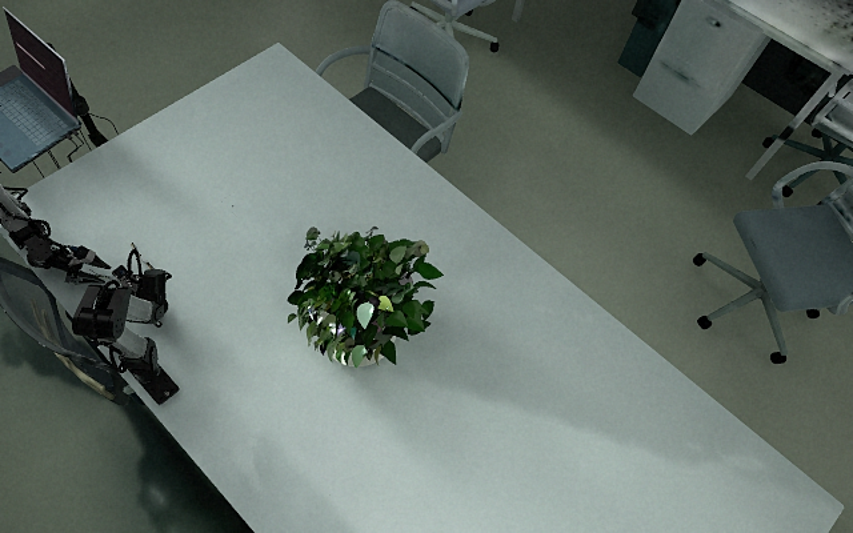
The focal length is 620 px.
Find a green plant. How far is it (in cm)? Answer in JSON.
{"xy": [347, 316], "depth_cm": 159.9}
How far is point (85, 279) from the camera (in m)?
1.84
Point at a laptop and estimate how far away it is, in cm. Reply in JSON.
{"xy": [51, 108], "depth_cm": 200.5}
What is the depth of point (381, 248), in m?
1.67
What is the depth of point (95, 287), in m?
1.44
